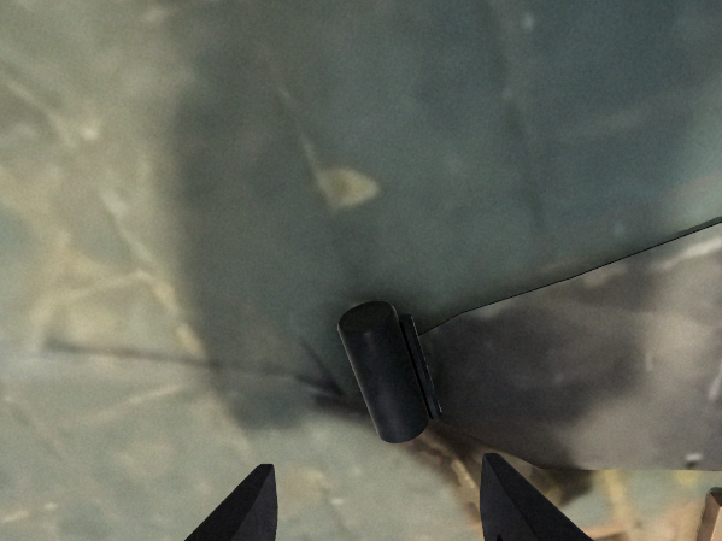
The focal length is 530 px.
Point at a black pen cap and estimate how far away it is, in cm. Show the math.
Position in the image: (404, 409)
Edge pixels: (366, 302), (417, 435)
Apparent size = √((417 - 366)² + (435 - 302)²) = 142 px
Actual size ≈ 3.4 cm
Distance from the camera = focal length · actual size / apparent size = 530 · 3.4 / 142 = 12.7 cm
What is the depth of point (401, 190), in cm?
11.8
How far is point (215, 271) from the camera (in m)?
0.12
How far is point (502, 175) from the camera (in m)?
0.12
